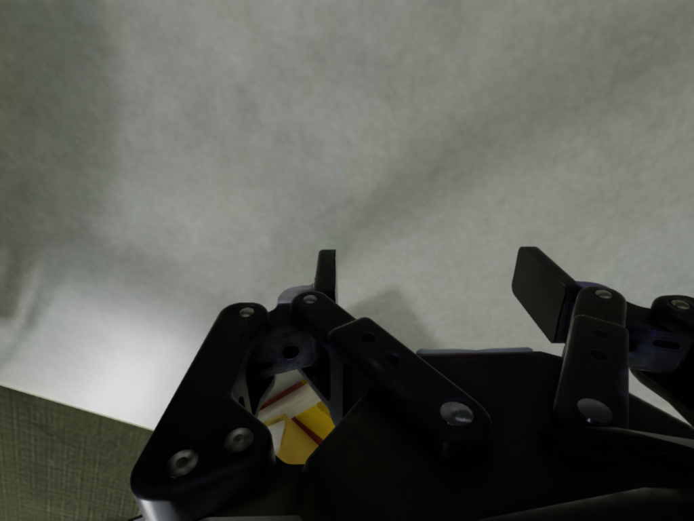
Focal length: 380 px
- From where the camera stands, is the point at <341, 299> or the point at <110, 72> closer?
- the point at <110, 72>
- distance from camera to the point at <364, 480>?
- 0.066 meters
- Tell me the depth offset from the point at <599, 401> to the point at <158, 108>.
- 0.166 meters
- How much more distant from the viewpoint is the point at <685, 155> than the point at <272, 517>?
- 0.171 meters
